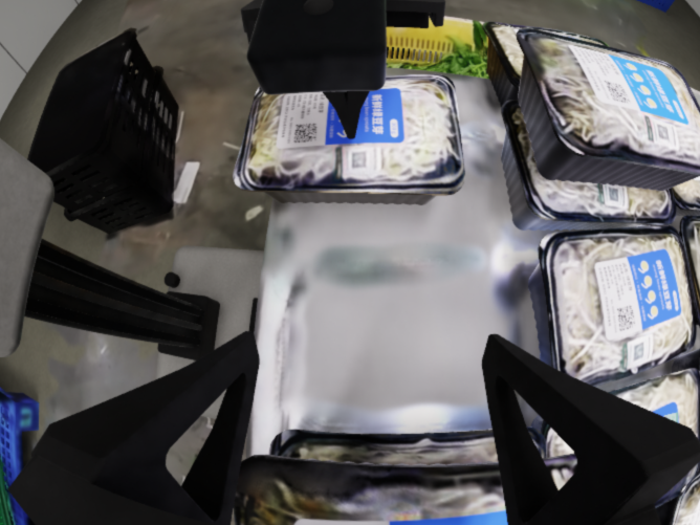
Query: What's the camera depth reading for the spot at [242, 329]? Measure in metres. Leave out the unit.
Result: 0.844
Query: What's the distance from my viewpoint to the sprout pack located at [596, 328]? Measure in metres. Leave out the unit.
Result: 0.203
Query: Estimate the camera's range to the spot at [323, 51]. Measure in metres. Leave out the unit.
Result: 0.084
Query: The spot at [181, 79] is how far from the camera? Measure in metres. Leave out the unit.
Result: 1.398
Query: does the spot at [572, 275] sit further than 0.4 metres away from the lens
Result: No.
